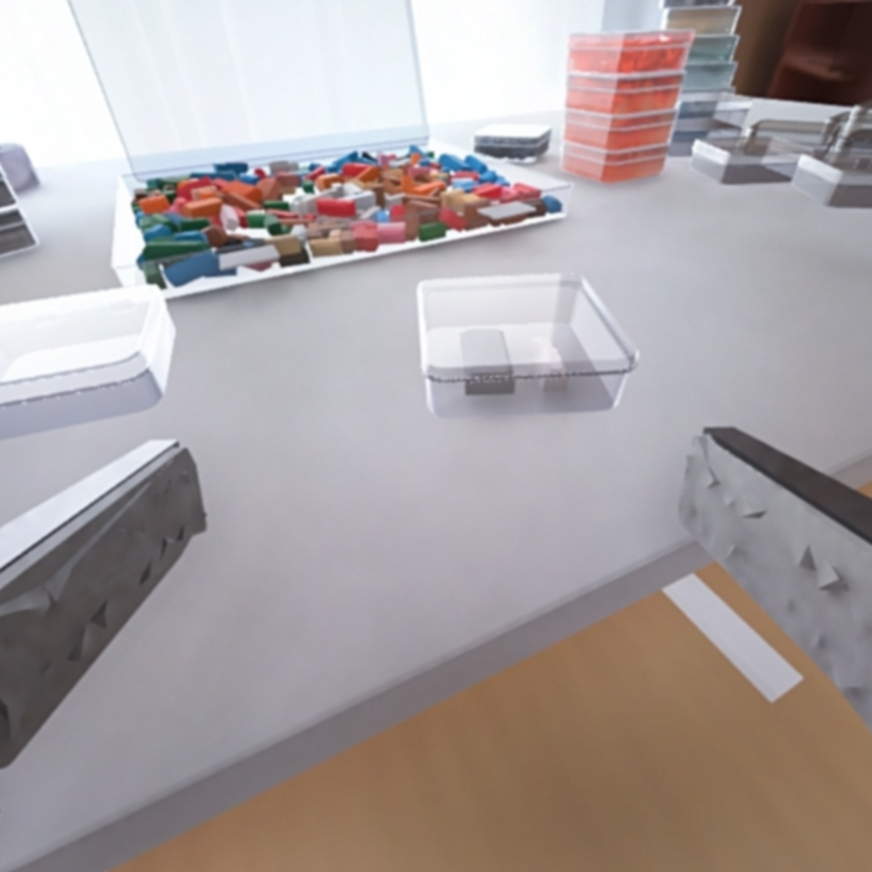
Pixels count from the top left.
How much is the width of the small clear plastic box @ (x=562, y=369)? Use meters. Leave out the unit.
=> 0.056
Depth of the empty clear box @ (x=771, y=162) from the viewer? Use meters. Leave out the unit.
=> 0.291
